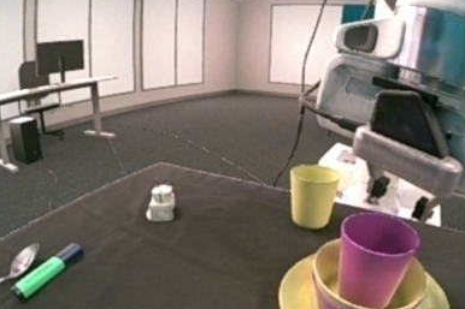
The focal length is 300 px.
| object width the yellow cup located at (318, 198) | 0.064 m. |
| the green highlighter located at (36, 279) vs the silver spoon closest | The green highlighter. |
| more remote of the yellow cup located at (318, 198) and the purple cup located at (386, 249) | The yellow cup. |
